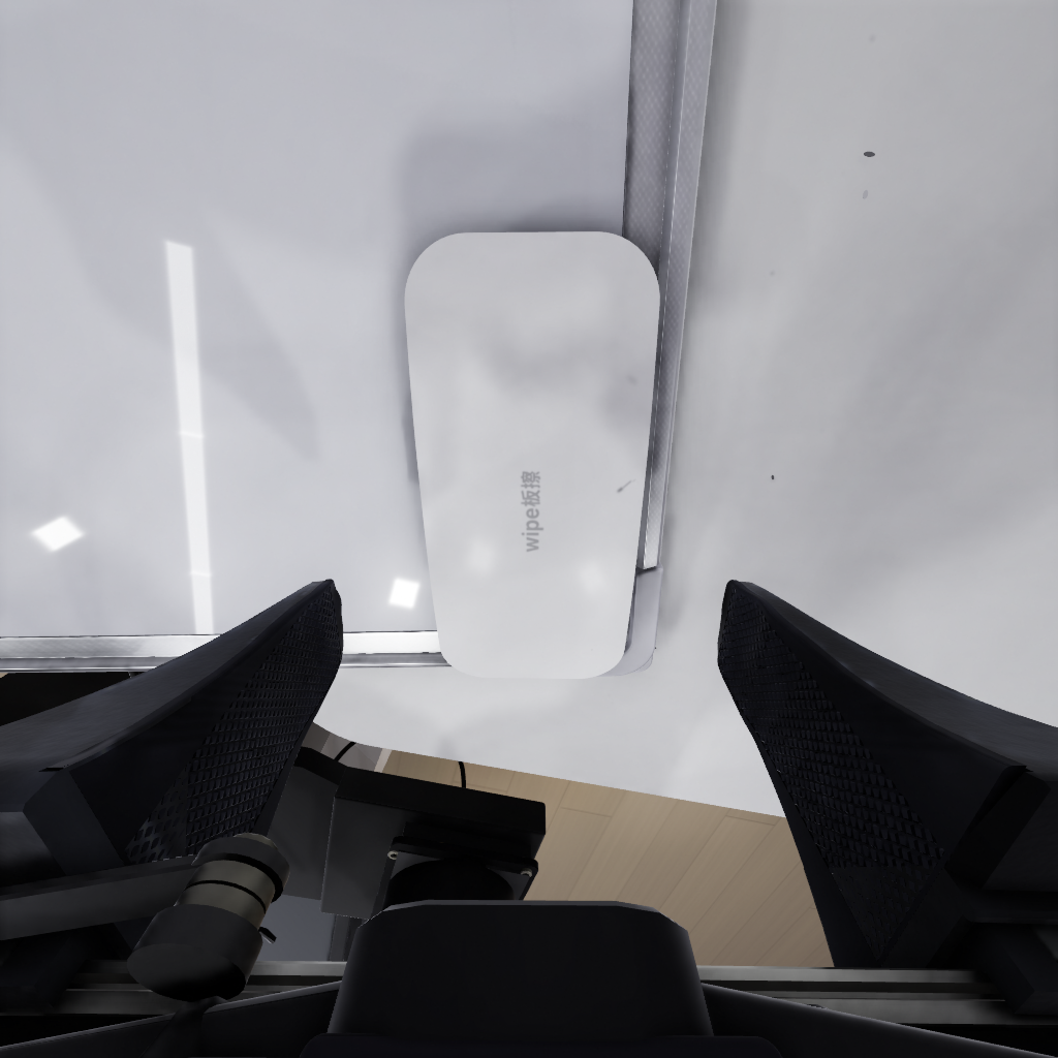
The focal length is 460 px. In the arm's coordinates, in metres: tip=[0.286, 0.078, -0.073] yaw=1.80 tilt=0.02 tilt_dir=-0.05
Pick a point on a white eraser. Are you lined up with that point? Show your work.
White eraser: at (550, 461)
Going straight down, the gripper lands at: (533, 583)
Error right in the picture ≈ 0.004 m
Error up in the picture ≈ 0.036 m
Picture right, in the arm's axes = (cos(yaw), sin(yaw)) = (cos(1.80), sin(1.80)) = (-0.227, 0.974)
Picture up, in the arm's axes = (-sin(yaw), cos(yaw)) = (-0.974, -0.227)
Move = error right × picture right + error up × picture up = 0.004 × (-0.227, 0.974) + 0.036 × (-0.974, -0.227) = (-0.036, -0.004) m
Goal = tip + move = (0.286, 0.078) + (-0.036, -0.004) = (0.250, 0.074) m
Length of the move = √((-0.036)² + (-0.004)²) = 0.036 m
Lined up (within 0.02 m)? 0.036 ≥ 0.02, so no
